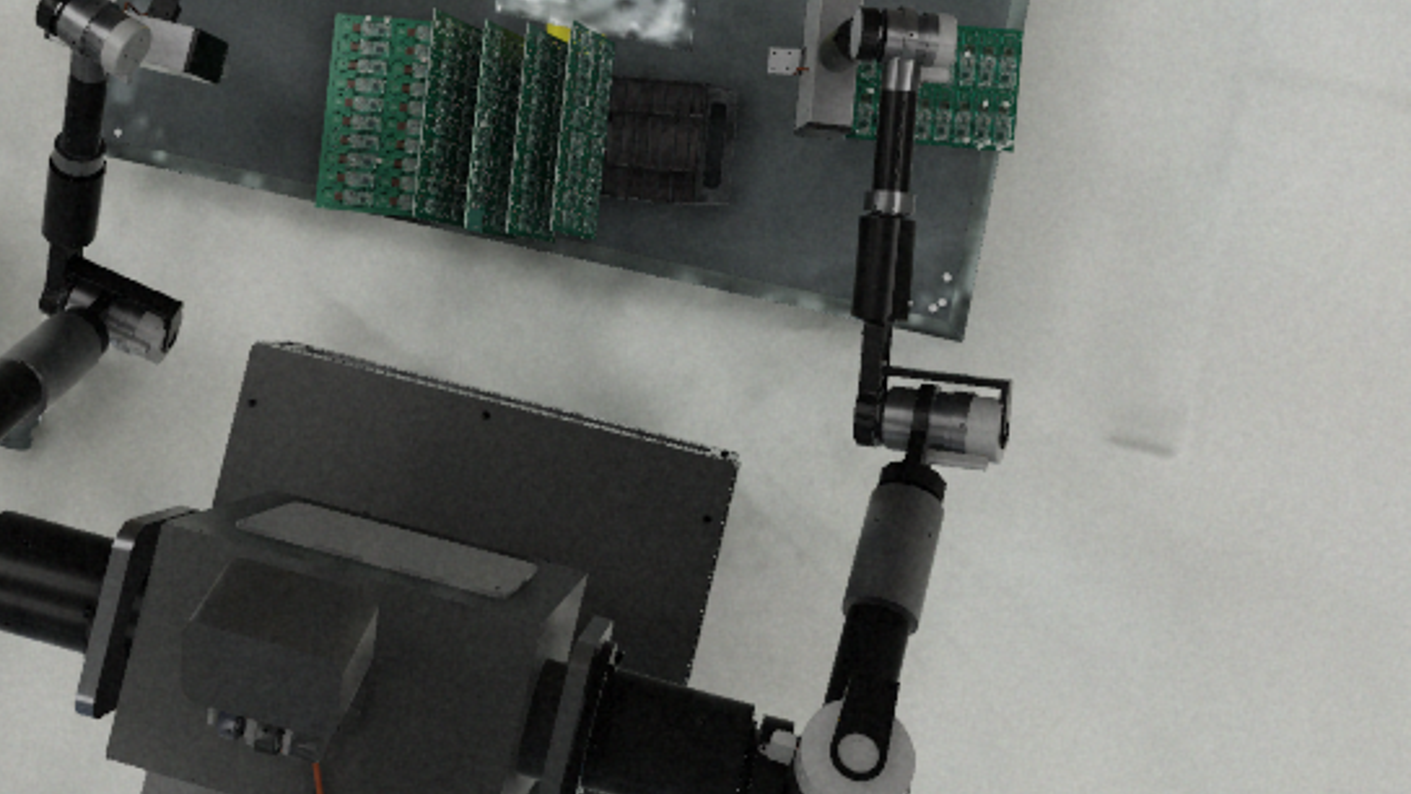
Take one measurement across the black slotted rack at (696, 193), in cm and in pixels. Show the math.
Physical span: about 13.9 cm
Edge pixels: (663, 204), (675, 80)
Apparent span = sqrt((675 - 663)^2 + (204 - 80)^2) = 125 px
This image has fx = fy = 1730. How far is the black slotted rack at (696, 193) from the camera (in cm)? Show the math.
Distance from the camera = focal length * physical span / apparent span = 1730 * 13.9 / 125 = 192.4 cm
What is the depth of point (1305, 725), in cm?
195.6
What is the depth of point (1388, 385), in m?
1.97
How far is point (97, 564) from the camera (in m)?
1.37
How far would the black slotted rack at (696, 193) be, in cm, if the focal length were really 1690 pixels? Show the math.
Distance from the camera = focal length * physical span / apparent span = 1690 * 13.9 / 125 = 187.9 cm
